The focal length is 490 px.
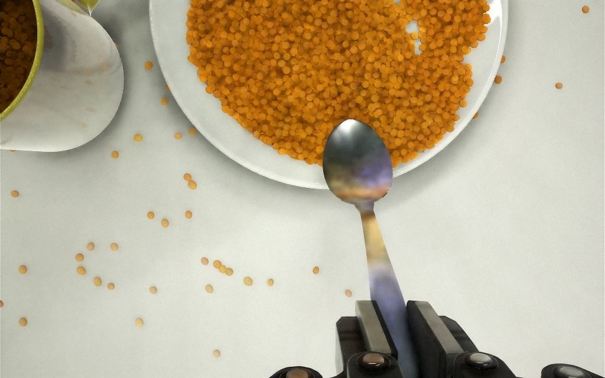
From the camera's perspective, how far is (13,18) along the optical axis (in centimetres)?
24.8

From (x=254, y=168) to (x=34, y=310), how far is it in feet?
0.491

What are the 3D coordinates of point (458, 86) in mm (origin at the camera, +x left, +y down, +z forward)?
(-85, -56, 269)

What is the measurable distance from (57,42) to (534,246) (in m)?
0.267

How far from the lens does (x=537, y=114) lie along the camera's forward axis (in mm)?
287

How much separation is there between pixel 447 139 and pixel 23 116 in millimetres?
199

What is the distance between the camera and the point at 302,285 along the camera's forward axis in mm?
285

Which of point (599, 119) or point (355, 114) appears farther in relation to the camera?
point (599, 119)

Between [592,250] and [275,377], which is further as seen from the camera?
[592,250]

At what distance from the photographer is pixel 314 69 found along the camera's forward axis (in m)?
0.270

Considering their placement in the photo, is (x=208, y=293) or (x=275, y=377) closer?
(x=275, y=377)

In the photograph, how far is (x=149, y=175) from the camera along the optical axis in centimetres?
27.8

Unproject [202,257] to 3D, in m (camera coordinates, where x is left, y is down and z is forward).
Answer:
(0.057, 0.039, 0.281)

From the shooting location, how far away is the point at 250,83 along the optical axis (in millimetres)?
268

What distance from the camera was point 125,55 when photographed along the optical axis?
0.904ft

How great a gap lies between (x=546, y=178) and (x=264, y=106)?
0.169 m

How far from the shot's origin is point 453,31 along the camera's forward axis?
0.885ft
